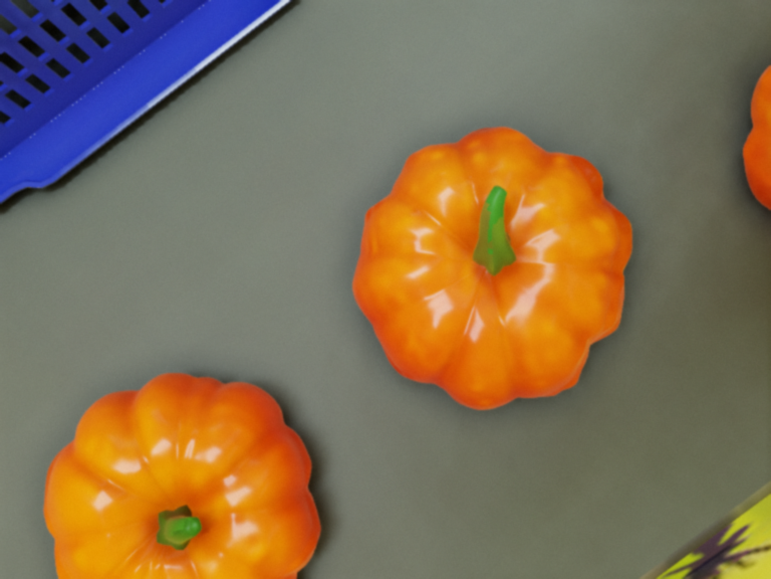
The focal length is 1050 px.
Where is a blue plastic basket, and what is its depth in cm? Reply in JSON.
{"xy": [170, 24], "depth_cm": 34.7}
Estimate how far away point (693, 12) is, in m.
0.345
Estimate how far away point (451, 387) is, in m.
0.314
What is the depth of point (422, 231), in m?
0.301
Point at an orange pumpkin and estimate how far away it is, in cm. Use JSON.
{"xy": [529, 234], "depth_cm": 30.0}
